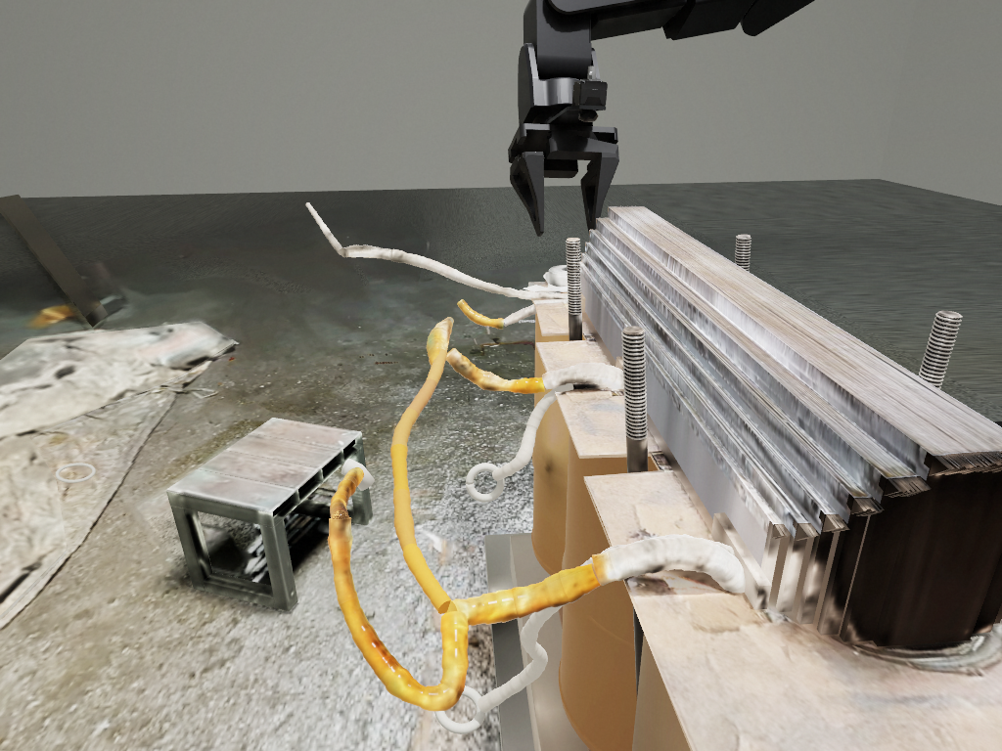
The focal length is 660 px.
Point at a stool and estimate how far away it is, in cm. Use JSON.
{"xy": [254, 496], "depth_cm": 91.5}
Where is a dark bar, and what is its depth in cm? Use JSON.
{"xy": [88, 309], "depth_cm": 206.9}
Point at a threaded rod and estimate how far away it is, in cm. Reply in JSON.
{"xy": [633, 347], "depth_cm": 33.8}
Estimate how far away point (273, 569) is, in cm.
92.4
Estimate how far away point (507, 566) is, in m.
0.908
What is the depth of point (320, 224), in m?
0.716
